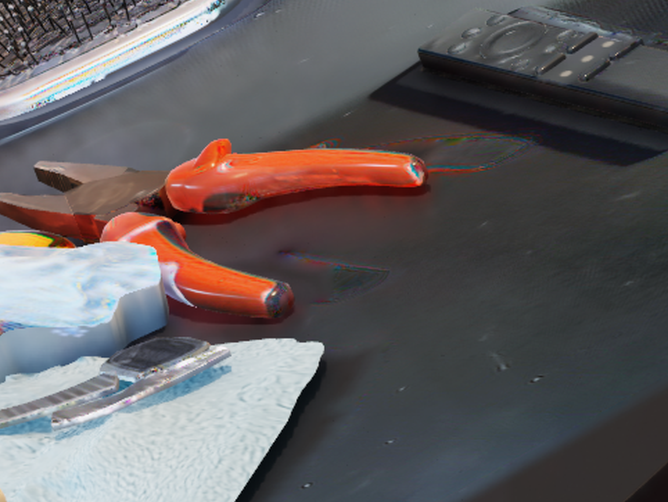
**Question:** What's the depth to the orange handled pliers at pixel [146, 210]? I need it in cm.
**Answer:** Seen from the camera, the orange handled pliers at pixel [146, 210] lies at a depth of 145 cm.

**Question:** Looking at this photo, is the spot at pixel [74, 31] or the spot at pixel [180, 468] farther from where the picture was taken?
**Answer:** Ranking the spot at pixel [74, 31] and the spot at pixel [180, 468] by depth, the farther comes out as the spot at pixel [74, 31].

**Question:** How far away from the viewer does the silver wristwatch at pixel [186, 362] sit? I need it in cm.
**Answer:** Looking through the camera, the silver wristwatch at pixel [186, 362] is about 132 cm away.

